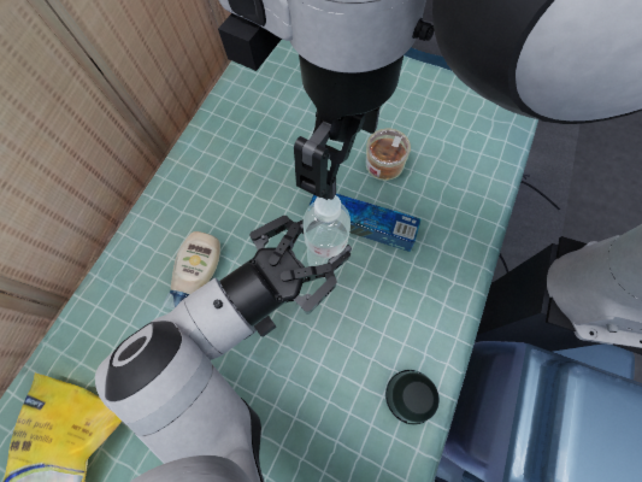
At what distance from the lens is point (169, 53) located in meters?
1.004

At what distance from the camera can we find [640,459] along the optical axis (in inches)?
22.34

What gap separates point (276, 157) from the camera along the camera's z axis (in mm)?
801

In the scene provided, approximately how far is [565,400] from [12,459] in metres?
0.865

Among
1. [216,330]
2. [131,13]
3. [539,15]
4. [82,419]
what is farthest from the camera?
[131,13]

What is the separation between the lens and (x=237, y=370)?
0.646 metres

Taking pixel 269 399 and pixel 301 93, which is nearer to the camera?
pixel 269 399

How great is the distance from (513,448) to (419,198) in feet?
1.572

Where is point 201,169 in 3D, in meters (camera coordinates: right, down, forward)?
(-0.255, -0.153, 0.797)

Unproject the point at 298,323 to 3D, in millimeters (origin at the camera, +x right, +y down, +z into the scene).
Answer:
(-41, 149, 671)

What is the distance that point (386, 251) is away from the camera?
713 millimetres

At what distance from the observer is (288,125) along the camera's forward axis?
82.8 centimetres

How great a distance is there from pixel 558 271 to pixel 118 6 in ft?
3.406

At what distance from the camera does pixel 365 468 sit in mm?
585

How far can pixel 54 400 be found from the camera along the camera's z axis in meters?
0.595

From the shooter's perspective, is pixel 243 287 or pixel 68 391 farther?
pixel 68 391

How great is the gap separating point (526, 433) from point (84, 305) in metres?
0.833
